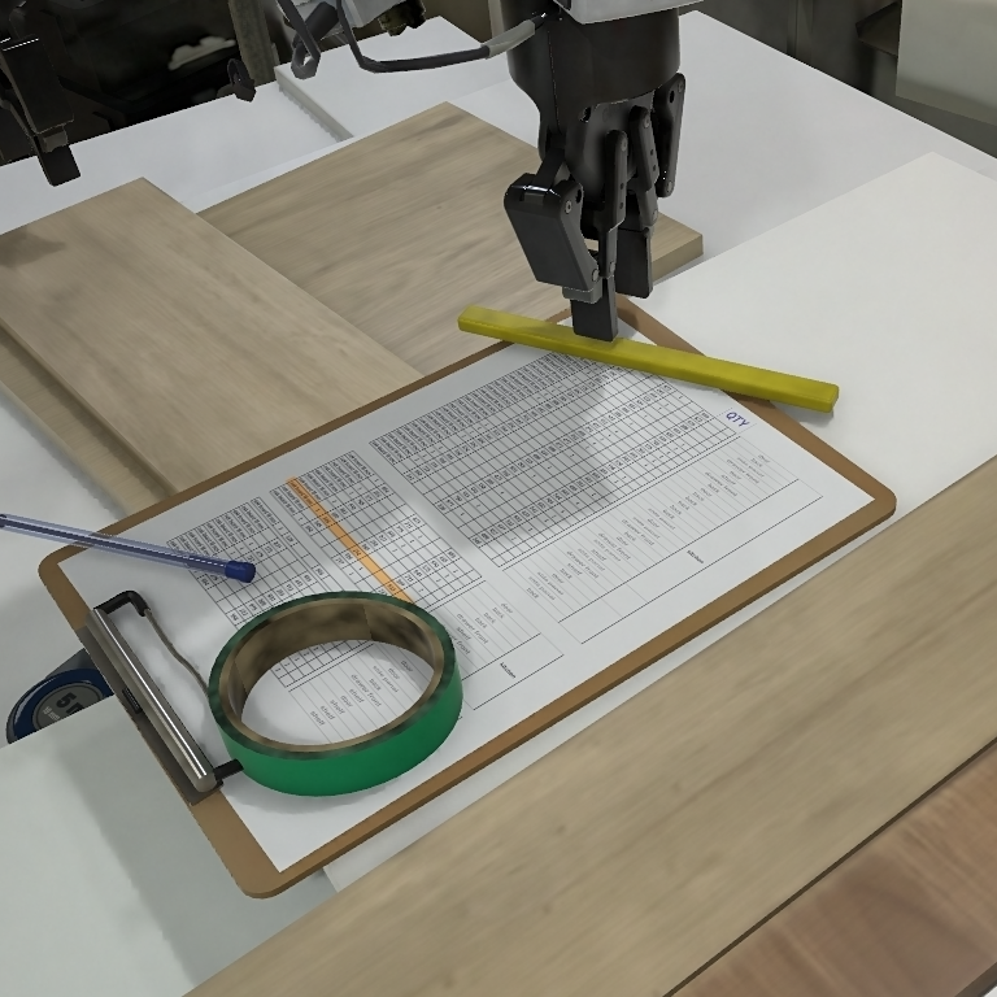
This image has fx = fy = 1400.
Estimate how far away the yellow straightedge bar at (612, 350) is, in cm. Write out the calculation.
Physical span ≈ 20.5 cm
Opposite edges: (459, 316), (837, 400)
Span in the image = √((837 - 459)² + (400 - 316)²) = 387 px
Depth = focal length · physical span / span in the image = 1400 · 20.5 / 387 = 74.2 cm
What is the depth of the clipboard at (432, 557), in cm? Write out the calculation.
Physical span ≈ 30.9 cm
Opposite edges: (142, 737), (711, 386)
Span in the image = √((711 - 142)² + (737 - 386)²) = 669 px
Depth = focal length · physical span / span in the image = 1400 · 30.9 / 669 = 64.7 cm
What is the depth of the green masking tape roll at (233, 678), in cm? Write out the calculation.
Physical span ≈ 9.2 cm
Opposite edges: (215, 722), (456, 662)
Span in the image = √((456 - 215)² + (722 - 662)²) = 248 px
Depth = focal length · physical span / span in the image = 1400 · 9.2 / 248 = 51.9 cm
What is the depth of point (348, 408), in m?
0.88
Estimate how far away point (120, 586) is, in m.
0.61
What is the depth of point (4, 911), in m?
0.56
